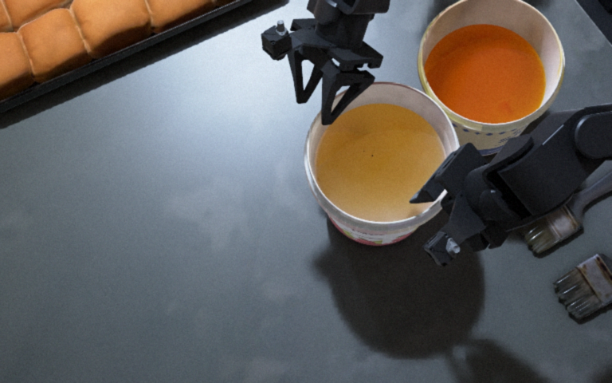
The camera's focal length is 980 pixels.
Would you say the grey handled brush seen at (586,277) lies more than 2.5 m from where the camera is? Format: JSON Answer: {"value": false}
Would you say point (32,185) lies more than 2.6 m from where the camera is? Format: JSON Answer: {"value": false}
Would you say point (590,212) lies more than 0.7 m from where the camera is? Format: JSON Answer: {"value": true}
Would you say point (112,36) lies more than 3 m from where the camera is? Format: JSON Answer: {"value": false}
Would you say point (45,76) lies more than 1.1 m from where the camera is? Format: JSON Answer: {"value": true}
